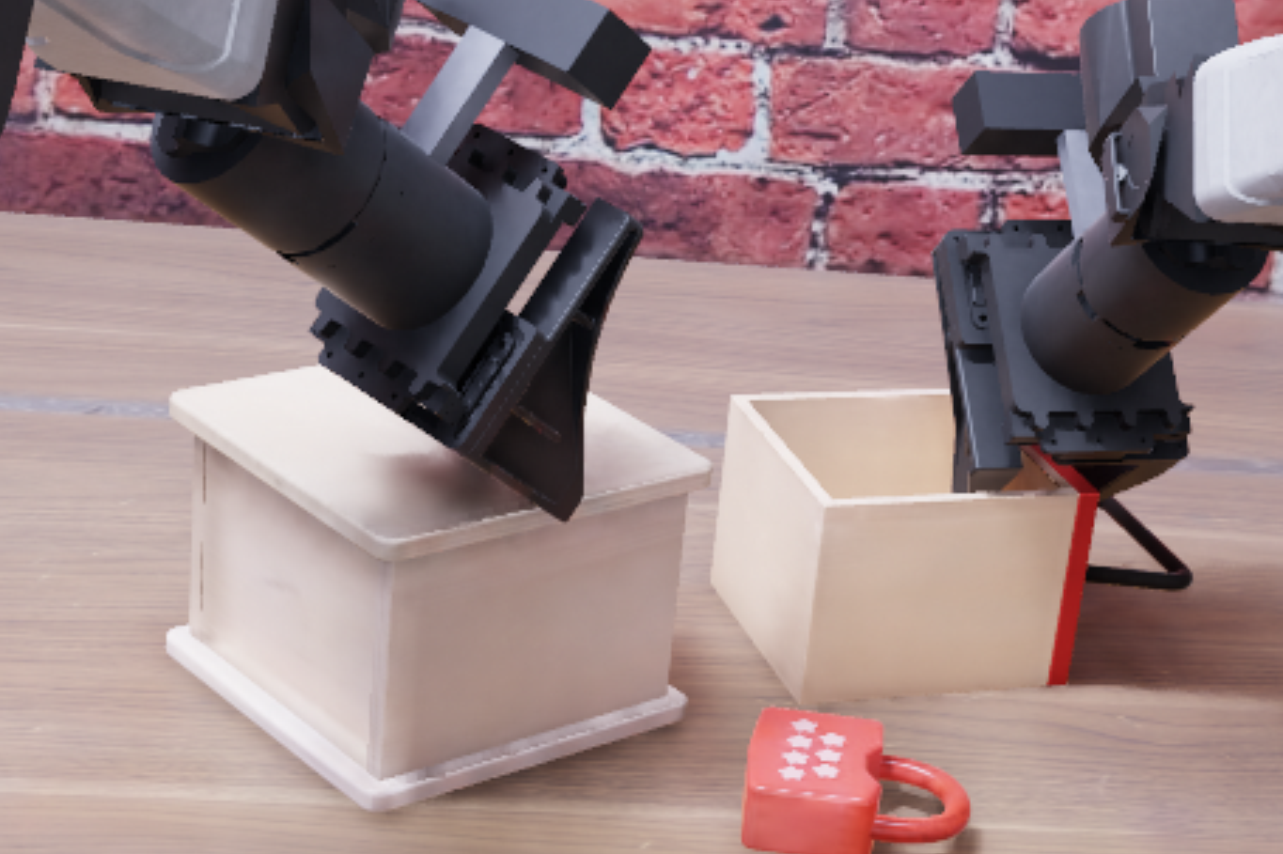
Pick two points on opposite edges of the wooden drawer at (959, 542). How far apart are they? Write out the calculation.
True size ~ 19.4 cm
Edges: (713, 550), (1155, 537)
Apparent size = sqrt((1155 - 713)**2 + (550 - 537)**2) = 442 px
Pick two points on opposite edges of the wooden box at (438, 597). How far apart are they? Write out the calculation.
True size ~ 18.7 cm
Edges: (192, 574), (673, 620)
Apparent size = sqrt((673 - 192)**2 + (620 - 574)**2) = 483 px
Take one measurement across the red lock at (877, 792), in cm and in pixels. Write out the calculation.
True size ~ 8.6 cm
Edges: (744, 776), (969, 804)
Apparent size = sqrt((969 - 744)**2 + (804 - 776)**2) = 227 px
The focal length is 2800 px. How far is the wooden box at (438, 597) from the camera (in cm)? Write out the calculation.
Distance from the camera = focal length * true size / apparent size = 2800 * 18.7 / 483 = 108.4 cm
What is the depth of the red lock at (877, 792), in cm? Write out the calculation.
Distance from the camera = focal length * true size / apparent size = 2800 * 8.6 / 227 = 106.1 cm
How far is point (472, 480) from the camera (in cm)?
102.2
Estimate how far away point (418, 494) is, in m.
1.00
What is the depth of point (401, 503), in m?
1.00
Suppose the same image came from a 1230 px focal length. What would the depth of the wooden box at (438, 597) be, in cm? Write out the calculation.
Distance from the camera = focal length * true size / apparent size = 1230 * 18.7 / 483 = 47.6 cm
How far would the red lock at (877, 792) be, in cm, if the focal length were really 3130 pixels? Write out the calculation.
Distance from the camera = focal length * true size / apparent size = 3130 * 8.6 / 227 = 118.6 cm
